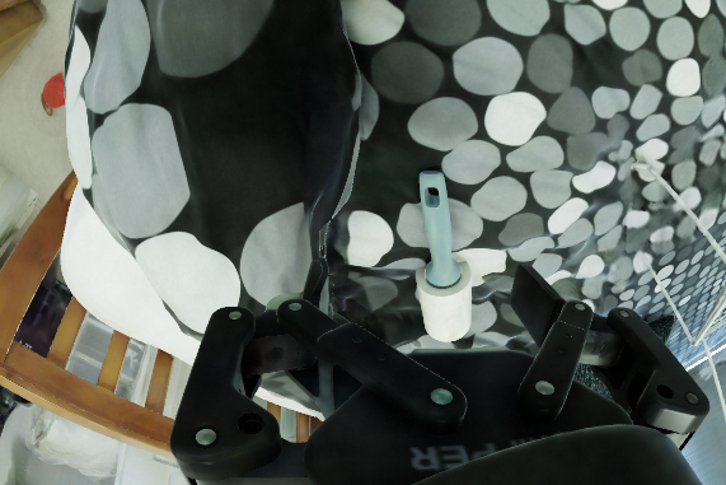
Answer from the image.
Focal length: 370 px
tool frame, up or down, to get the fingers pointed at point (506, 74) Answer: Up.
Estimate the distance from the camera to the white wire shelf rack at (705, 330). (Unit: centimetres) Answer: Approximately 30.3 cm.
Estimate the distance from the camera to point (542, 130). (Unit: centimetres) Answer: Approximately 28.3 cm.
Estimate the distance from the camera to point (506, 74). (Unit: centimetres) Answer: Approximately 24.3 cm.
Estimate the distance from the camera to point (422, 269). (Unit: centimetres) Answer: Approximately 40.9 cm.
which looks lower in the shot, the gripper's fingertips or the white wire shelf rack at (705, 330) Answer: The white wire shelf rack at (705, 330).
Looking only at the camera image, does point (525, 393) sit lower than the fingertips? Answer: Yes.
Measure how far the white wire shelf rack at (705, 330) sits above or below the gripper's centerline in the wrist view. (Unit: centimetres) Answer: Down: 13.0 cm.
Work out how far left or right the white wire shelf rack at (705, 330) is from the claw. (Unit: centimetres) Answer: Right: 39.7 cm.
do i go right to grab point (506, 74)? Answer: Yes.
